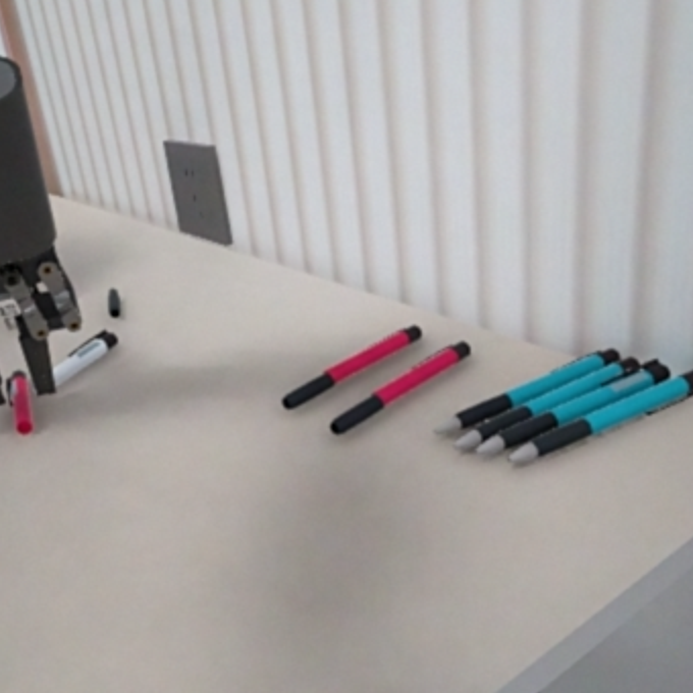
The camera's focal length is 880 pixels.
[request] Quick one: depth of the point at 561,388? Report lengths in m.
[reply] 0.498 meters
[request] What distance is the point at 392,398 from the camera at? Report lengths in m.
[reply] 0.519 meters
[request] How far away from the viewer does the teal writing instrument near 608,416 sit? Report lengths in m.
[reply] 0.471 meters
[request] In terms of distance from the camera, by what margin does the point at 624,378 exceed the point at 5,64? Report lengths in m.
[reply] 0.105 meters
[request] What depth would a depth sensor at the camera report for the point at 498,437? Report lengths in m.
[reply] 0.462 meters
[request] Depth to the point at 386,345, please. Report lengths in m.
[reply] 0.574 meters
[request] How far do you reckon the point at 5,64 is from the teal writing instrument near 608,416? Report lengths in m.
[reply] 0.346 meters
